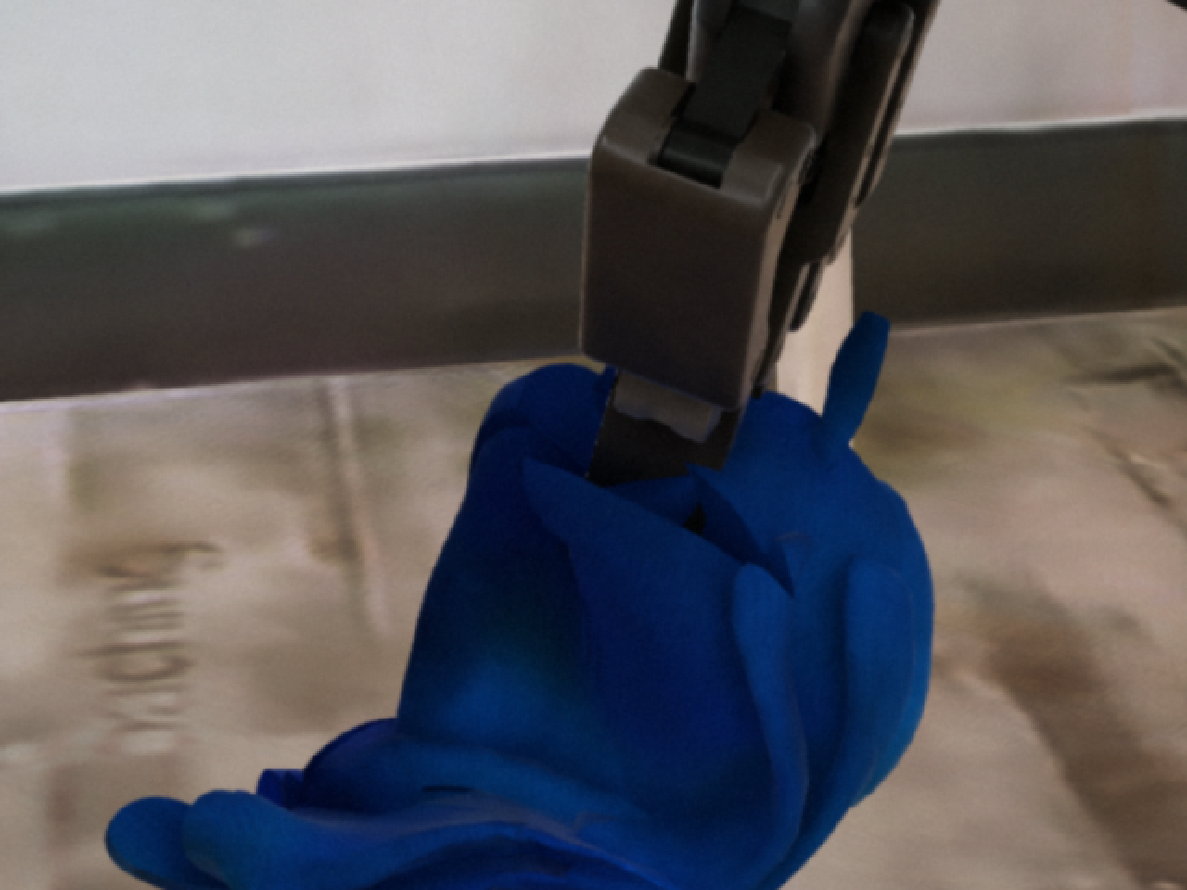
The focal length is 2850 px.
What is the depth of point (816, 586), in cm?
47.0
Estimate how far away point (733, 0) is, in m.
0.408
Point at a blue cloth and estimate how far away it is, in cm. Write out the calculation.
Location: (726, 744)
Edge pixels: (445, 540), (804, 865)
Span in pixels = sqrt((804 - 445)^2 + (865 - 540)^2) = 484 px
True span: about 8.5 cm
Distance from the camera = focal length * true span / span in pixels = 2850 * 8.5 / 484 = 50.1 cm
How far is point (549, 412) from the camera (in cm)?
49.9
